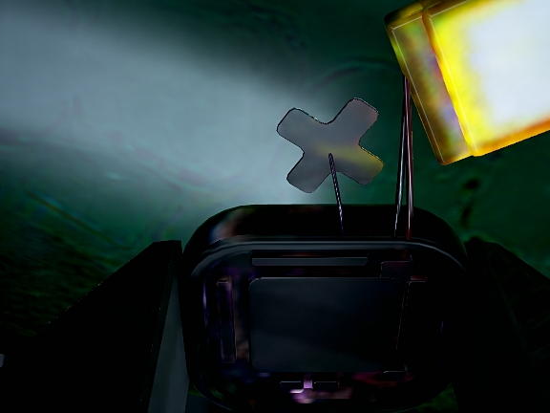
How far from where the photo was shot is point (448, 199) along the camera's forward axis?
170mm

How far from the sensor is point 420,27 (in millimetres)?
85

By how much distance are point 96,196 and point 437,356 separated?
3.73 inches

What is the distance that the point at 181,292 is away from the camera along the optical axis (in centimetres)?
10.4

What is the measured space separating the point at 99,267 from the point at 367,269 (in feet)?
0.326

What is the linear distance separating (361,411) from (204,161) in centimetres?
7.2

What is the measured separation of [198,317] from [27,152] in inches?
3.04

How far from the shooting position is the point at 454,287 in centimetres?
10.4

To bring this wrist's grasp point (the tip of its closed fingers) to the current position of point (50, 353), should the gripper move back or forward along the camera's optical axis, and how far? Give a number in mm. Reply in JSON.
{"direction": "back", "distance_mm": 28}

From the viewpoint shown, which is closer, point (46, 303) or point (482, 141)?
point (482, 141)

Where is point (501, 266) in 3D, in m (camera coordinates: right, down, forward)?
(0.035, 0.009, 0.104)

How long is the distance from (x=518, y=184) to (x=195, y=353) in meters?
0.097

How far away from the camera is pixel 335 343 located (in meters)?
0.112

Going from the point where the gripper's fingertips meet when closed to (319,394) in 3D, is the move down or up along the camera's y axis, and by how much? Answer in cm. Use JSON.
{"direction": "down", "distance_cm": 1.8}

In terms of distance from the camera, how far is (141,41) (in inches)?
5.72

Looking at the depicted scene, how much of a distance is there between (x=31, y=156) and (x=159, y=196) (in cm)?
3.2

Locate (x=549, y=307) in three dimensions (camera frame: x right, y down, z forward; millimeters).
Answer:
(39, 14, 97)

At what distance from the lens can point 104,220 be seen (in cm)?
17.3

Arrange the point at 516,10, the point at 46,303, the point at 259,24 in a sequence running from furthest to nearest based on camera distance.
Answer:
the point at 46,303, the point at 259,24, the point at 516,10

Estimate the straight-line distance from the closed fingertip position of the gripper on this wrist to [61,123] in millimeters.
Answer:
78

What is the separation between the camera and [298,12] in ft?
0.465

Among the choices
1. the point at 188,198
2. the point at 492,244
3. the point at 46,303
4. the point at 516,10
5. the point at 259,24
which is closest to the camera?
the point at 516,10

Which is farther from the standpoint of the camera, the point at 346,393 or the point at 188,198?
the point at 188,198

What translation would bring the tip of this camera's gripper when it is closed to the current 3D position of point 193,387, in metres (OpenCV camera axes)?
(-0.033, 0.041, 0.095)

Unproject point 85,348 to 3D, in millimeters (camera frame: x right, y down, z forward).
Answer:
(-26, 19, 91)

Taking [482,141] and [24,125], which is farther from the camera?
[24,125]

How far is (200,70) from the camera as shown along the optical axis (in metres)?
0.149
